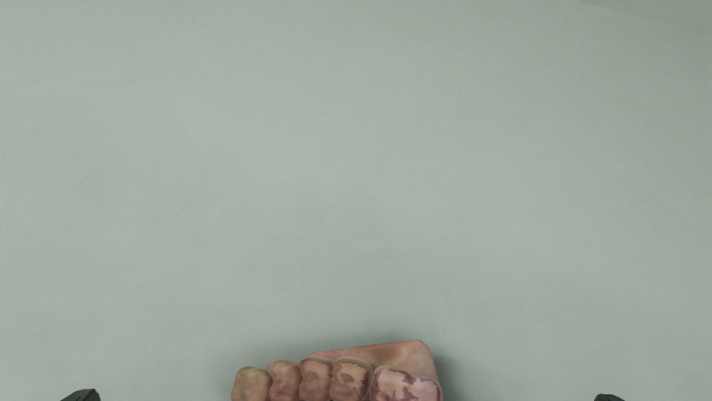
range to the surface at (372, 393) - 13.9 centimetres.
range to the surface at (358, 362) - 14.2 centimetres.
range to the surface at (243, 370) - 14.0 centimetres.
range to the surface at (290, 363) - 14.1 centimetres.
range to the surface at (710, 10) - 22.2 centimetres.
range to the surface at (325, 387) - 13.8 centimetres.
